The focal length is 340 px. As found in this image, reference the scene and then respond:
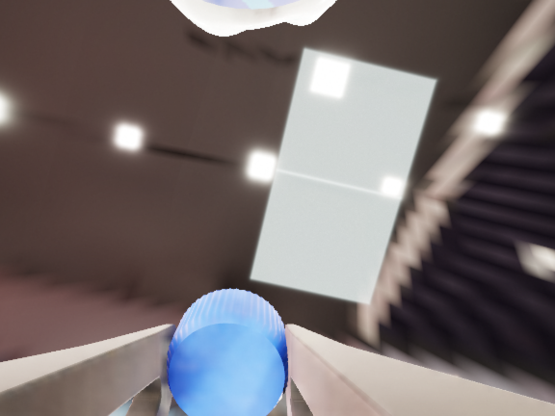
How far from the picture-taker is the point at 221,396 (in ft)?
0.254

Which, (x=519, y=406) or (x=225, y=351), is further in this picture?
(x=225, y=351)

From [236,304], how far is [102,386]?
0.122ft

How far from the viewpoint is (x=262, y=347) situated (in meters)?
0.076

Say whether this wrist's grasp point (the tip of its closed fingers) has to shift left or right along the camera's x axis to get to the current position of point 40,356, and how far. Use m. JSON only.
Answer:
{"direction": "left", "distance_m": 0.021}

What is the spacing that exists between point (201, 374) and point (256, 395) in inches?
0.55

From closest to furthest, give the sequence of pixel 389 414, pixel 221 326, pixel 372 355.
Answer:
pixel 389 414 < pixel 372 355 < pixel 221 326

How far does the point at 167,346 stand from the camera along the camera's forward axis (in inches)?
3.06

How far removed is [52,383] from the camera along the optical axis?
0.036 meters

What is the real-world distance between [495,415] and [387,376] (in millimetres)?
12

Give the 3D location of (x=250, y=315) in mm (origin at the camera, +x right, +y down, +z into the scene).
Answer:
(-7, 26, 78)

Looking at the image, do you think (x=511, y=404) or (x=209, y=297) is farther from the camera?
(x=209, y=297)

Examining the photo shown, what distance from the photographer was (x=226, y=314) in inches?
3.02

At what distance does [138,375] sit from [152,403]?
1.6 cm

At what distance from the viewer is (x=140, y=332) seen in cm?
6.9

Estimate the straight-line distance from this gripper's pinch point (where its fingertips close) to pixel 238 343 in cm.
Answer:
1.5

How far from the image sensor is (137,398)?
0.236ft

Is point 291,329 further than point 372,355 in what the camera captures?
Yes

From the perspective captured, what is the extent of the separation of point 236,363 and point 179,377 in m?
0.014

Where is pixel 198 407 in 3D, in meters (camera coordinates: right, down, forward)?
(-0.019, 0.048, 0.077)

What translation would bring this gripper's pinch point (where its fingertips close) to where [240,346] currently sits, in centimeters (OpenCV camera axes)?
(0.4, -0.6, -1.3)

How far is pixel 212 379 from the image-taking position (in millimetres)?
77

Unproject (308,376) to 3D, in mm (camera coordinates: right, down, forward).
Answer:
(5, 28, 54)

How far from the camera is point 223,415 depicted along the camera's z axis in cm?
7.8

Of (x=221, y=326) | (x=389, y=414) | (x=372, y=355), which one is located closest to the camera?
(x=389, y=414)
